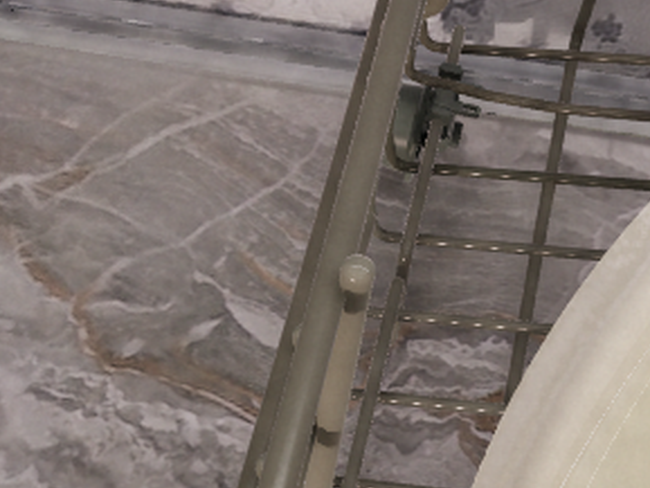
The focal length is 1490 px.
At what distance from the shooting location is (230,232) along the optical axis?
0.502 m

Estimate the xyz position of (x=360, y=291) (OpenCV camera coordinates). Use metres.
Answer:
(0.005, 0.006, 0.195)

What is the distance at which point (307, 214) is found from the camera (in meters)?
0.509

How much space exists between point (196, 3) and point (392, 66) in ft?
1.181

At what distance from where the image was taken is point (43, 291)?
1.580ft

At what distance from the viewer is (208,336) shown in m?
0.476

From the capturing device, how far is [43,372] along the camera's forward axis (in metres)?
0.464

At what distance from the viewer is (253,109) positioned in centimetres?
53.5

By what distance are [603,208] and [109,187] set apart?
171 millimetres

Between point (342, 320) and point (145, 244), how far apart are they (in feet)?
0.988

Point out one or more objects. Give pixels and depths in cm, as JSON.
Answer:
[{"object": "metal wire dish rack", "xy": [307, 426], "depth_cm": 18.4}]

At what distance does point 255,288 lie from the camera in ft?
1.604

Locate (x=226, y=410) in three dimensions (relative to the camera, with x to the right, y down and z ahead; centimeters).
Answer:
(-3.0, 5.1, 46.1)

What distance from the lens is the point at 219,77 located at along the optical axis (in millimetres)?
543
